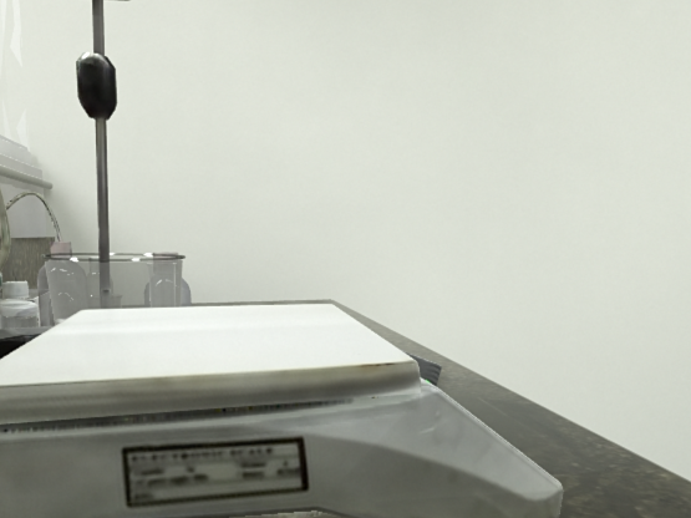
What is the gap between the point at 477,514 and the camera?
321mm

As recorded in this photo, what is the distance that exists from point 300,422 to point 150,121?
159.3 cm

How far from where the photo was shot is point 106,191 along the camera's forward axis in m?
0.775

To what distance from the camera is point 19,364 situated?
333 millimetres

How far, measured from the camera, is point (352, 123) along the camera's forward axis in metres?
1.879

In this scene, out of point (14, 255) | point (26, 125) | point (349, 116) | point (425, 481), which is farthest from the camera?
point (349, 116)

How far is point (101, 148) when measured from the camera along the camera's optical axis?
0.772 m

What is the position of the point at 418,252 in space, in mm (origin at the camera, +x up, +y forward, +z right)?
(18, 1921, 203)

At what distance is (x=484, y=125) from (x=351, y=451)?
5.699 feet

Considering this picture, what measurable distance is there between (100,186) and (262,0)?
119.6 cm

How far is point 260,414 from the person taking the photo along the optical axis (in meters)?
0.308

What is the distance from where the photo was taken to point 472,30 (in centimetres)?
193.0

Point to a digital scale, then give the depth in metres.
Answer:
[233,478], 0.302 metres

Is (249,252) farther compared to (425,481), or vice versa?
(249,252)

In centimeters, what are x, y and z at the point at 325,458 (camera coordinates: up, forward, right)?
(-8.8, 30.9, -0.8)

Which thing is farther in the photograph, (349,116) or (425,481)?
(349,116)

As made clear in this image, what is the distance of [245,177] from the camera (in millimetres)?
1835

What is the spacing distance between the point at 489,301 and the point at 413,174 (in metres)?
0.413
